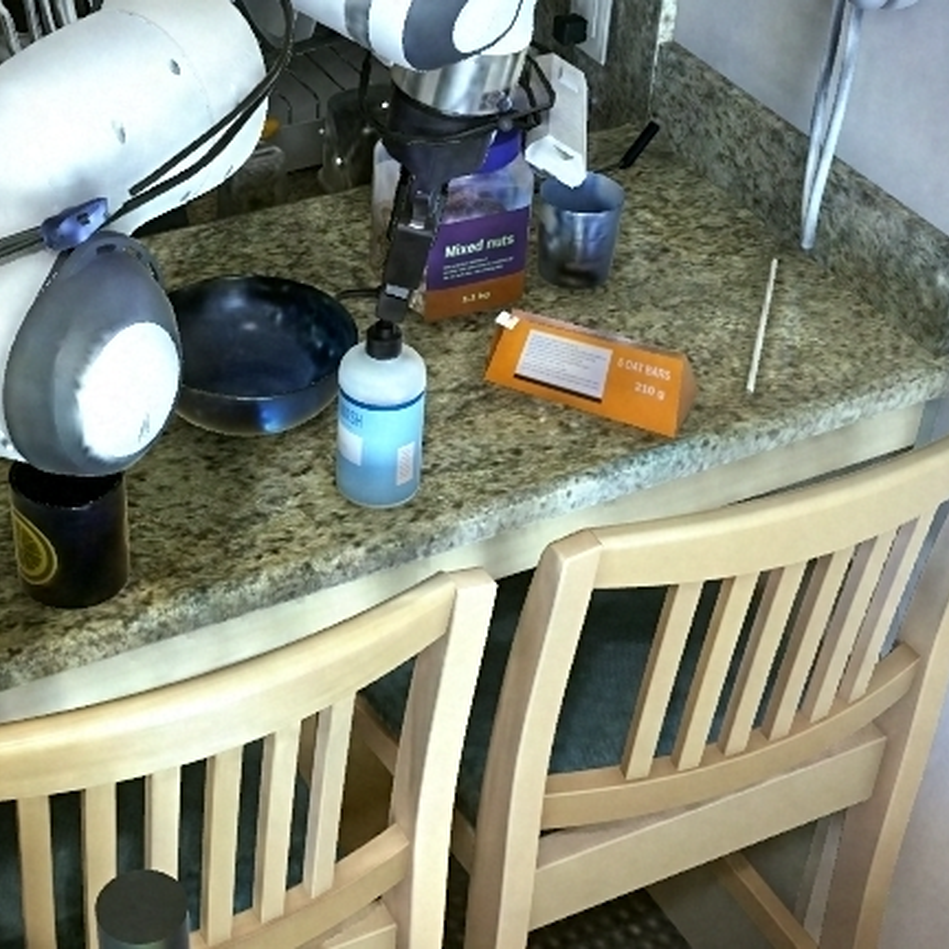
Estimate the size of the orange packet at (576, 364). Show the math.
True span ≈ 18.0 cm
Edges: (492, 339), (694, 400)
Span in pixels = √((694 - 492)² + (400 - 339)²) = 211 px
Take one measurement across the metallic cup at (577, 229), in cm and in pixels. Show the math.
True span ≈ 7.3 cm
Edges: (538, 229), (619, 231)
Span in pixels = √((619 - 538)² + (231 - 229)²) = 81 px
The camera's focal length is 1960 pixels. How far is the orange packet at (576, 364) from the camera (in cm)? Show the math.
Depth = focal length × true span / span in pixels = 1960 × 18.0 / 211 = 167.2 cm
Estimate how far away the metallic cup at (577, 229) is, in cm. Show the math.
Depth = focal length × true span / span in pixels = 1960 × 7.3 / 81 = 176.6 cm
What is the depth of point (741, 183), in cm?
192.3
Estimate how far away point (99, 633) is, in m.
1.43
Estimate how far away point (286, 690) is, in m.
1.31
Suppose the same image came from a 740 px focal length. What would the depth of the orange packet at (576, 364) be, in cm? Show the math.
Depth = focal length × true span / span in pixels = 740 × 18.0 / 211 = 63.1 cm
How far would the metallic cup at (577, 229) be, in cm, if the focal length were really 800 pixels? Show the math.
Depth = focal length × true span / span in pixels = 800 × 7.3 / 81 = 72.1 cm
